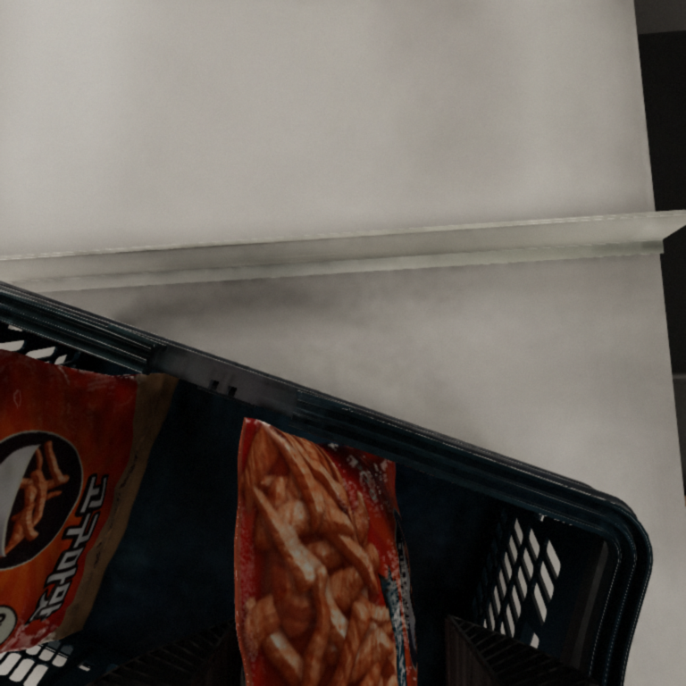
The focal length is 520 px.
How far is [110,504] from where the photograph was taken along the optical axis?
0.291 metres

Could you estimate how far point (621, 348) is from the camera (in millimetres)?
333

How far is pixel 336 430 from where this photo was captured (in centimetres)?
18.2

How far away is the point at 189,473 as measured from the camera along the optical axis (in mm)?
337

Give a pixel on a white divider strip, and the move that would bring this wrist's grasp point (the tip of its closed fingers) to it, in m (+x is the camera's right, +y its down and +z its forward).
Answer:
[589,242], offset (0.160, -0.170, 0.157)

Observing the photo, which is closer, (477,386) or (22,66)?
(477,386)

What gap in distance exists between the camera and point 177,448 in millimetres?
339

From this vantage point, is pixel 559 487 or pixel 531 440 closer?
pixel 559 487

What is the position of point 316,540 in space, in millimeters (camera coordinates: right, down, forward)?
(-7, 56, 147)

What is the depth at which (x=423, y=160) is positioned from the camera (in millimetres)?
360

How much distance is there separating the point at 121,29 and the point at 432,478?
0.396 metres

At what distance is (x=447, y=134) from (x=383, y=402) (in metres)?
0.191

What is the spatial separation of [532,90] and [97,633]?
460 mm

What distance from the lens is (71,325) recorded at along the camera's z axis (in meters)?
0.194

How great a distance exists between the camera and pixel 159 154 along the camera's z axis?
37.6cm

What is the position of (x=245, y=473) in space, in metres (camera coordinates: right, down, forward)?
(-0.024, 0.033, 0.130)

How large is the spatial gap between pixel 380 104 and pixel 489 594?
320 mm

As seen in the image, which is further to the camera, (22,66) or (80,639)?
(22,66)
